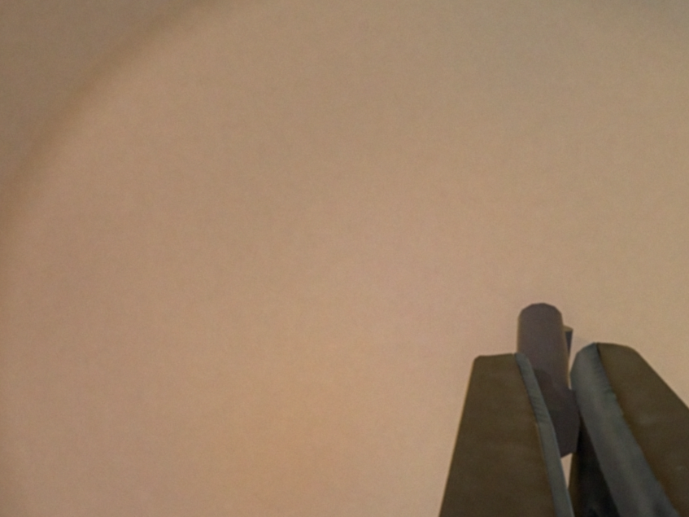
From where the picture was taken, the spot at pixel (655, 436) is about 89 mm away.
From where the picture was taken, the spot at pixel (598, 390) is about 97 mm away.
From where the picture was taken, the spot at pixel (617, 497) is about 89 mm away.
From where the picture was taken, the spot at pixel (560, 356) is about 113 mm away.
